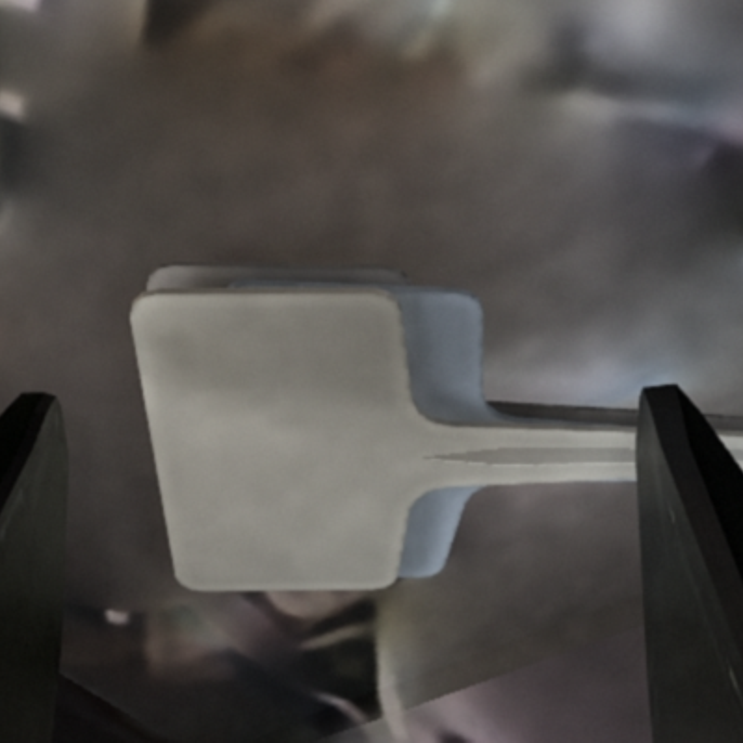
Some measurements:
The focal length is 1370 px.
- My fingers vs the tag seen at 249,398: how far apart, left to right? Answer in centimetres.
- 1.5 centimetres left
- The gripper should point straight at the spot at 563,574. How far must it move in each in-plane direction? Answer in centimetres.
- 3.2 centimetres right; 4.0 centimetres down
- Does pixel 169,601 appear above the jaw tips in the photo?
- No
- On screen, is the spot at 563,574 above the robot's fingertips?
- No
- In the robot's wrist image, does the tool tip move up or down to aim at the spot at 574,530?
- Down
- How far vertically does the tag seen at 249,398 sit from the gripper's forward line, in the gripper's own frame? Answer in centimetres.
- 0.5 centimetres up
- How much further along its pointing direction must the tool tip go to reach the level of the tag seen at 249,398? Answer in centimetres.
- 1.0 centimetres
